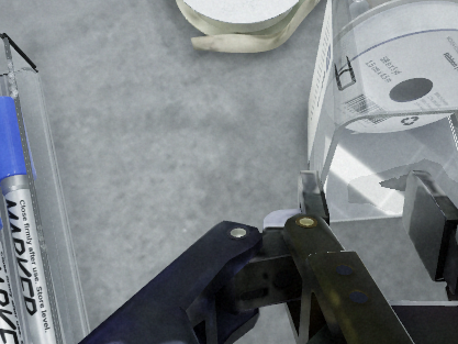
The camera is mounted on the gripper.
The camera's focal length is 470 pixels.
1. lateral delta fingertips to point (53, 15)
left 16.0 centimetres
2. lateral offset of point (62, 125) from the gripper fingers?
left 14.7 centimetres
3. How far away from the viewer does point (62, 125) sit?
about 25.3 centimetres
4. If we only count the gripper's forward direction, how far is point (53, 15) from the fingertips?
about 12.7 centimetres
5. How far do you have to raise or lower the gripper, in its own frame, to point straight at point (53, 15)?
up 5.4 centimetres
